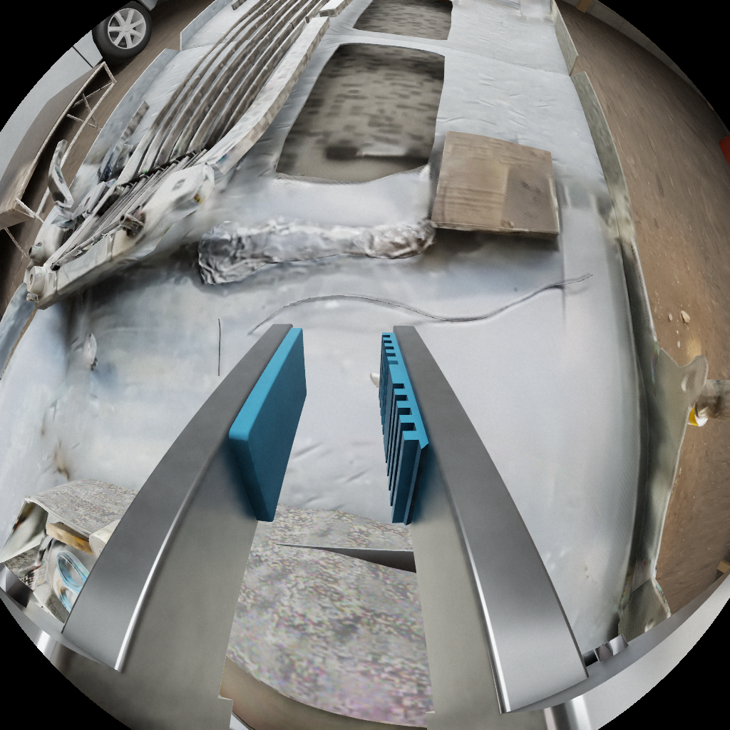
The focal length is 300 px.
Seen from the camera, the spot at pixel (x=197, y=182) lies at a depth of 15 centimeters.
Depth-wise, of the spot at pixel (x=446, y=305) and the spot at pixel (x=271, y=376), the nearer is the spot at pixel (x=271, y=376).
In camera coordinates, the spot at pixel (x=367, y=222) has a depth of 23 centimeters.
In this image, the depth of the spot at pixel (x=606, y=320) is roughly 19 centimeters.
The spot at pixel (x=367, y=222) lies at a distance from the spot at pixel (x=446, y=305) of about 10 centimeters.
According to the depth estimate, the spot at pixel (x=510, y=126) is 23 centimeters from the camera.
